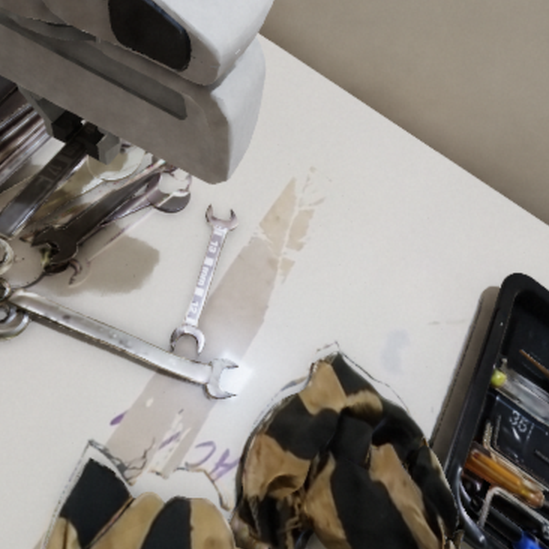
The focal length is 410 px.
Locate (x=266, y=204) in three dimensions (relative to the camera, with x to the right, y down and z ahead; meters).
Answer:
(-0.009, -0.072, 0.422)

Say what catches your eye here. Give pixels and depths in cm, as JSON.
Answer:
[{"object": "yellow tipped screwdriver", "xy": [539, 405], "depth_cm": 39.5}, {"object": "open spanner", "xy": [200, 291], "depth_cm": 35.9}, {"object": "grey combination spanner", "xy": [15, 210], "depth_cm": 23.9}]

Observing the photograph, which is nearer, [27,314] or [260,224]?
[27,314]

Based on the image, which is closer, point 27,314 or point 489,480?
point 27,314

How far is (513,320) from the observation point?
0.45 meters

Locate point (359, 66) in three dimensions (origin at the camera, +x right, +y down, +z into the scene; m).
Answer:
(0.107, -0.263, 0.509)

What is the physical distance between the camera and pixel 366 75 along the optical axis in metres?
0.51

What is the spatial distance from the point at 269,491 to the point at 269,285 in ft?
0.55

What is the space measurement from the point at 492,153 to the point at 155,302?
1.490 feet

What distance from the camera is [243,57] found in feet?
0.60

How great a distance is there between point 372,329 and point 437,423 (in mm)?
102

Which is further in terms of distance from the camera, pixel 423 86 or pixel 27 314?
pixel 423 86

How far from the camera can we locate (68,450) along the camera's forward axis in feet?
0.96

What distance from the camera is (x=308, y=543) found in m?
0.32

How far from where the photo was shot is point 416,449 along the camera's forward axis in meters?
0.33

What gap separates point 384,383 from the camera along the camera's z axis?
1.273 feet

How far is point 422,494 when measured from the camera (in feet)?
0.96
